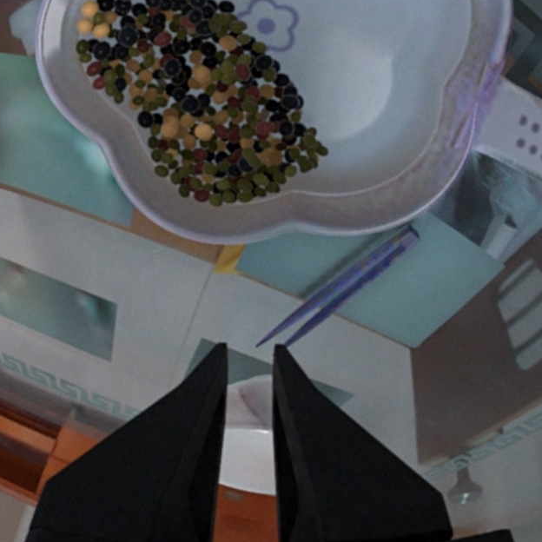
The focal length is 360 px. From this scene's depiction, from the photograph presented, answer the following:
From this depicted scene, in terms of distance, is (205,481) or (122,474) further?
(205,481)

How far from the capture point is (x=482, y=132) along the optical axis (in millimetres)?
98

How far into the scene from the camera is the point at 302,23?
109mm

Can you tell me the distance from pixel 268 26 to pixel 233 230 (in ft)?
0.257

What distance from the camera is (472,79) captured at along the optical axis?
9.0 cm

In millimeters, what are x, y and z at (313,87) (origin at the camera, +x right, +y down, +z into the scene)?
(16, -68, 124)

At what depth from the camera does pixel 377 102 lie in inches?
4.85

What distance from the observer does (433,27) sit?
0.100 meters

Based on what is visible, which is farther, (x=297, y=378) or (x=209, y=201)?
(x=209, y=201)

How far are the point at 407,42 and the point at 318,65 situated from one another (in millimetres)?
33

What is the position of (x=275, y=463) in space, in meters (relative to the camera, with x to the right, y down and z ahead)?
(0.002, 0.054, 0.092)

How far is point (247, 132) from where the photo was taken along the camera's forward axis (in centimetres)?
12.7

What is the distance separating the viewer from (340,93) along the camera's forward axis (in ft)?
0.405

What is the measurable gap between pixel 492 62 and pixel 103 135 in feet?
0.417

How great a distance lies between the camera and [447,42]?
101mm

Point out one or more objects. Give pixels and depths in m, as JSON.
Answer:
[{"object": "purple tweezers", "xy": [330, 289], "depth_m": 0.178}, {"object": "mixed beans", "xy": [263, 65], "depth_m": 0.110}]

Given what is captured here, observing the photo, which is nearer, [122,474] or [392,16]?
[122,474]

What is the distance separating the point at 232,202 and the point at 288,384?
0.077 meters
